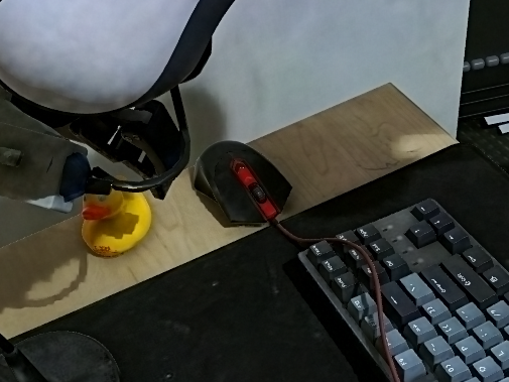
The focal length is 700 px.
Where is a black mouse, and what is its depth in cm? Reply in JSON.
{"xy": [266, 193], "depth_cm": 63.2}
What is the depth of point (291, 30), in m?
1.066
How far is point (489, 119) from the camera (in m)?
1.762
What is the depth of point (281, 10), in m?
1.035
